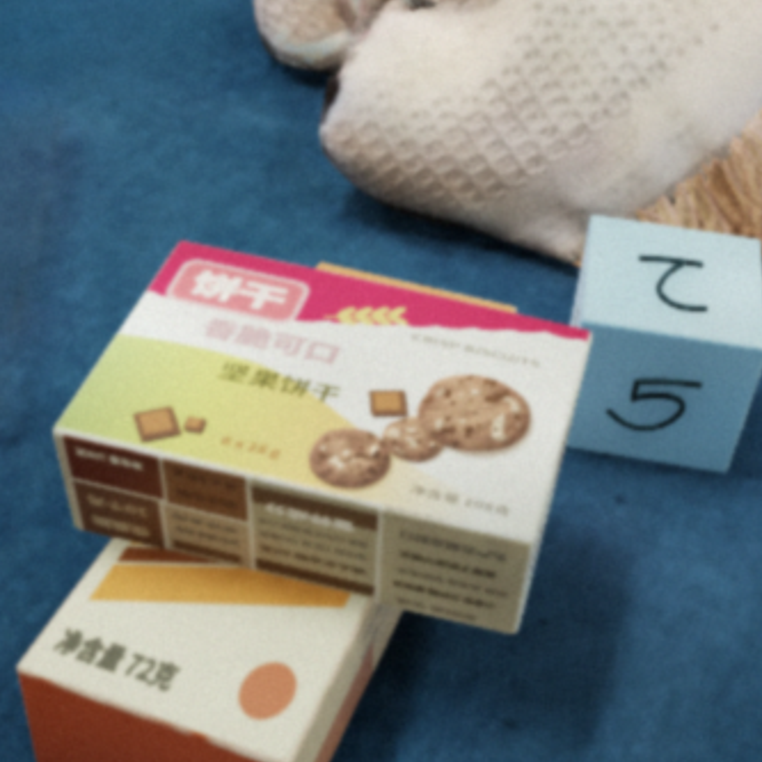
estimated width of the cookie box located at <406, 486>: 0.150 meters
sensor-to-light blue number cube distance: 0.486 meters
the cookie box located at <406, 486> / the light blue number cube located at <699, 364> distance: 0.159 meters
